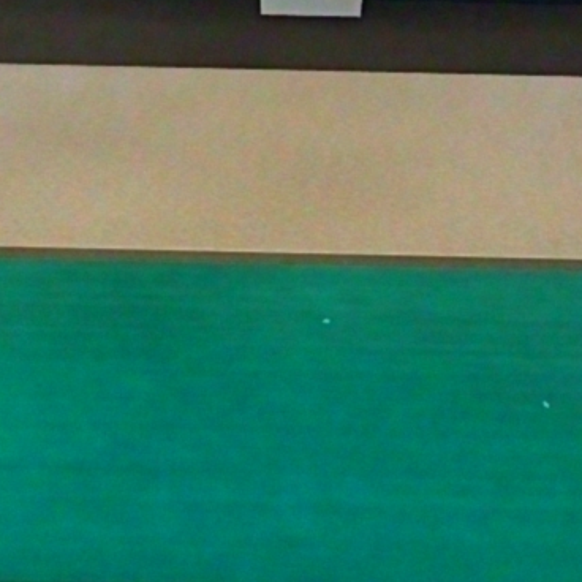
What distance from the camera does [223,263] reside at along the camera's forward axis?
46.6 centimetres

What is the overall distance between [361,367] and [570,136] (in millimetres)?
328

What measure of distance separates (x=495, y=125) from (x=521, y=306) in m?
0.24

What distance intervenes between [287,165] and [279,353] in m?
0.20

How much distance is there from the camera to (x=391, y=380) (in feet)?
1.26

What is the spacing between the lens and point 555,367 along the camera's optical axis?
0.40 meters

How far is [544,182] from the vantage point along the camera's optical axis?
558 mm

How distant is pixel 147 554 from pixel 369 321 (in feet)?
0.59

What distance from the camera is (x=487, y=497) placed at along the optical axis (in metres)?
0.32

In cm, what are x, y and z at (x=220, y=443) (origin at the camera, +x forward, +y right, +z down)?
(34.0, -3.0, 6.4)

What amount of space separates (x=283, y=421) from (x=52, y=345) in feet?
0.40

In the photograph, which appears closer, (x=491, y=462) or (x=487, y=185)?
(x=491, y=462)

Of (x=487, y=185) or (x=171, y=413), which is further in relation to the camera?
(x=487, y=185)

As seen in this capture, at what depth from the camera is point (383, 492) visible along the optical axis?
12.68 inches

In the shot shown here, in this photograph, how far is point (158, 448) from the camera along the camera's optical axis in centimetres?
33.5

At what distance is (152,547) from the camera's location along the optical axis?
29.1cm

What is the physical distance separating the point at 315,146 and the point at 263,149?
0.04 meters

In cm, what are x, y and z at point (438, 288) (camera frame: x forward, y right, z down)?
(45.4, 7.9, -0.1)

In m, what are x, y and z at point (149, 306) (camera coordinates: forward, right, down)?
(0.424, -0.074, 0.008)

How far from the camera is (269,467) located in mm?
330
